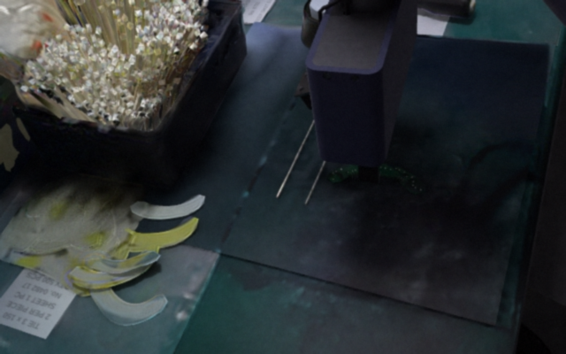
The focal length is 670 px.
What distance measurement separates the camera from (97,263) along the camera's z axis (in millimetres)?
544

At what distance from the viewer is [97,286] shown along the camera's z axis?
0.526 meters

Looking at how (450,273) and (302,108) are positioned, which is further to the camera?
(302,108)

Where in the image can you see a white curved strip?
[145,210]

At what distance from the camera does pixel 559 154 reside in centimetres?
117.3

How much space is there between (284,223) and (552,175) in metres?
0.758

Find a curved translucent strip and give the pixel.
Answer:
(100, 278)

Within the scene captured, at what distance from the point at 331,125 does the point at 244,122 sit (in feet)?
0.700

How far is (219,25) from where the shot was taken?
2.067 feet

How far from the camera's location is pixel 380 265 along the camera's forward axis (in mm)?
508

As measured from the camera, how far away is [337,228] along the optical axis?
0.535m

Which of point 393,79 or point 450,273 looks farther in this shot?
point 450,273

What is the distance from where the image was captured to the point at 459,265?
0.497 metres

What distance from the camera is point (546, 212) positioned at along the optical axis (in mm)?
1099

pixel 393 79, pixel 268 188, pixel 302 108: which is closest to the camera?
pixel 393 79

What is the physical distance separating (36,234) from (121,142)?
0.362 ft

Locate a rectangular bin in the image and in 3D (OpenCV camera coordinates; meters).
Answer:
(151, 148), at (-0.108, -0.024, 0.546)

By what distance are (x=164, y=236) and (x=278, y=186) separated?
0.342 feet

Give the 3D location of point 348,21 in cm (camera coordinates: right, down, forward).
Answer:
(4.1, -9.8, 42.0)

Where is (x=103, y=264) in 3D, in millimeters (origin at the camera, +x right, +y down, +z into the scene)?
(-146, 71, 541)

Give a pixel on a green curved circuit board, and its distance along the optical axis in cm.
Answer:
(419, 186), 54.6 cm

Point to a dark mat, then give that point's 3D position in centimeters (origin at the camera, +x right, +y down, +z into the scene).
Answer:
(402,249), at (9.2, 5.6, 51.4)
